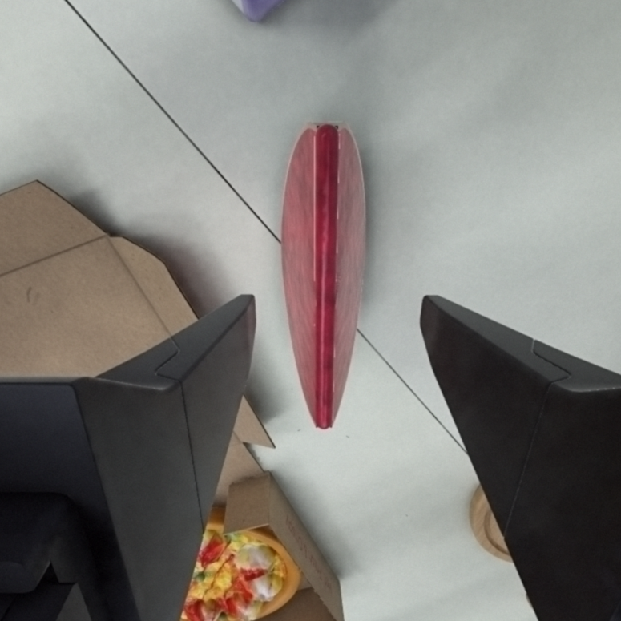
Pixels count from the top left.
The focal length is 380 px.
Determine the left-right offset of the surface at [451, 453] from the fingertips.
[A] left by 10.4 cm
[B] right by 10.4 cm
B
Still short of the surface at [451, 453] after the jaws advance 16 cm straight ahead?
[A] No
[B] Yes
A
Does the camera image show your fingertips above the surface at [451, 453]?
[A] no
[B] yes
B
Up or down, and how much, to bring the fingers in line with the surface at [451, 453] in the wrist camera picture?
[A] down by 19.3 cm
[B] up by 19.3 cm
A
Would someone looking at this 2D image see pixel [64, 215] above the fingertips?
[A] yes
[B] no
A
